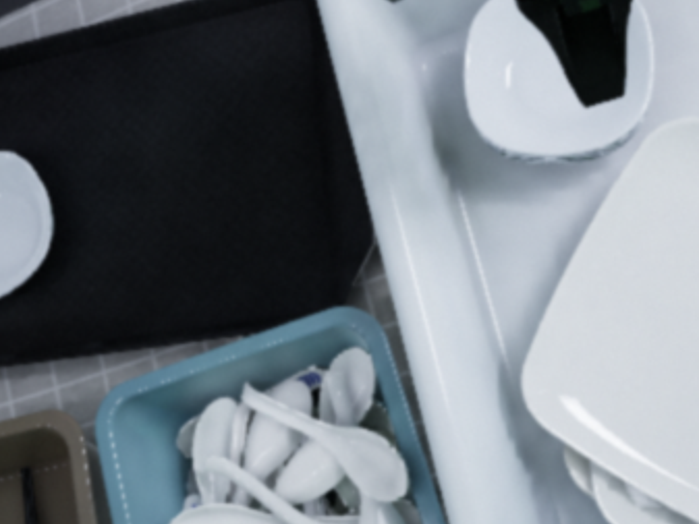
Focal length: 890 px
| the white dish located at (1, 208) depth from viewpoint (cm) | 79.5 |
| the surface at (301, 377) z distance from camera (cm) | 65.6 |
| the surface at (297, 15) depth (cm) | 73.6 |
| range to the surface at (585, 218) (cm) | 63.4 |
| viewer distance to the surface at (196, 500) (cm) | 66.0 |
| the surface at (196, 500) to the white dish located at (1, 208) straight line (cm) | 33.0 |
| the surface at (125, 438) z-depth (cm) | 64.1 |
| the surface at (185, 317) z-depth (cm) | 72.5 |
